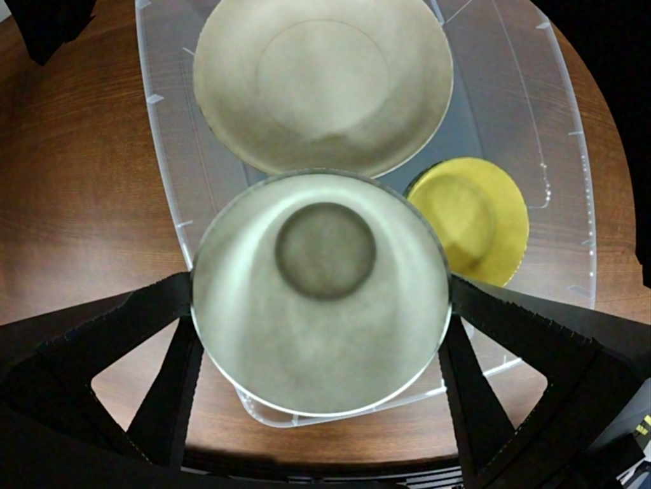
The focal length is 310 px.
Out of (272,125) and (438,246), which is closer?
(438,246)

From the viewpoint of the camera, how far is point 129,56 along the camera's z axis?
262mm

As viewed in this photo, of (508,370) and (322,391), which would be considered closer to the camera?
(322,391)

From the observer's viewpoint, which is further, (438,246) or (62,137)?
(62,137)

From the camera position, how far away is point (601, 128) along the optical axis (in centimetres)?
27.2

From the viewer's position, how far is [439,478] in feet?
1.143

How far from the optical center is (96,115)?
0.275 meters

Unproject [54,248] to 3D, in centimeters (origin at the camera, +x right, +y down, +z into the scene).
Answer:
(-36.9, 0.6, 30.6)

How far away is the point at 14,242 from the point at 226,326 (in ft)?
1.616

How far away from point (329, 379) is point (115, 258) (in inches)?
12.73

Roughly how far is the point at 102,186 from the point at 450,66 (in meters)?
0.377

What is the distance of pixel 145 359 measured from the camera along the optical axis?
1.092ft

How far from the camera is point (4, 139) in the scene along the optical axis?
274 mm

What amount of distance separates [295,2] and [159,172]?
218 mm

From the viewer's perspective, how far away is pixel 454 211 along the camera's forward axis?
10.42 inches

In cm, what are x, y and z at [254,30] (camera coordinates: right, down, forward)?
(-6.3, -19.1, 22.6)

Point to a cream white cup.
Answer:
(318, 281)

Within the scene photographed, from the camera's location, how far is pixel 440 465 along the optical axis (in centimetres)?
35.7
